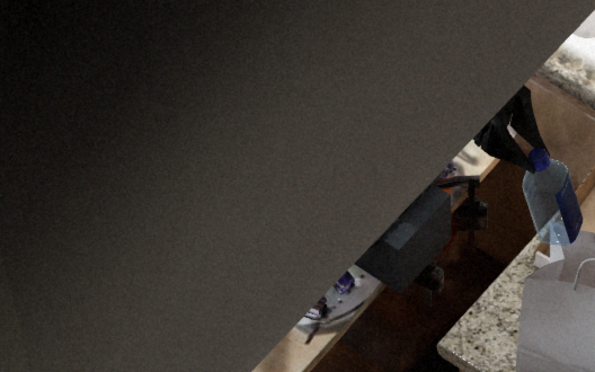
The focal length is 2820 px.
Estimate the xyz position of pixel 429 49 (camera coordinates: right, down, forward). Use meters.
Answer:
(0.126, -0.130, 2.679)

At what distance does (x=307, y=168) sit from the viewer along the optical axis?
8.515ft

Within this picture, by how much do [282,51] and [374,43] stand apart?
0.546 feet

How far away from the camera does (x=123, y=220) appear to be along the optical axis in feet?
7.723

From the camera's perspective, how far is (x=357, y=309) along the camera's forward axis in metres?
4.758

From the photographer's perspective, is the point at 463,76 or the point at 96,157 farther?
the point at 463,76

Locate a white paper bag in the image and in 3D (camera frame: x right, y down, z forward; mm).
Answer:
(587, 293), at (441, 163, 4286)

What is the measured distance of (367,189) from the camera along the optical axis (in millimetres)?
2735

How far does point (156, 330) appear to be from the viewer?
8.254 feet

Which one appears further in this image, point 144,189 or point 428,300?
point 428,300

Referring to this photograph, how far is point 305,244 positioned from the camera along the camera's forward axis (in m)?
2.682

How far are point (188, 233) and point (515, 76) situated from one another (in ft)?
1.805

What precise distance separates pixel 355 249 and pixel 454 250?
9.771 feet

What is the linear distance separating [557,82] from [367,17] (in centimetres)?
243.2

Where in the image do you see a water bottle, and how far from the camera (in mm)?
(542, 202), 4170 mm

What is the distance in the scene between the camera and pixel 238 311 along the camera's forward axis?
2.638 m

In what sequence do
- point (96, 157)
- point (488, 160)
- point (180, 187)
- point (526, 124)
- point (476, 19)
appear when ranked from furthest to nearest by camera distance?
point (488, 160), point (526, 124), point (476, 19), point (180, 187), point (96, 157)

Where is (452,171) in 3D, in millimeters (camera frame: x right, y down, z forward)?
(269, -24, 4896)

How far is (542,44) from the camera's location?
290.3 centimetres
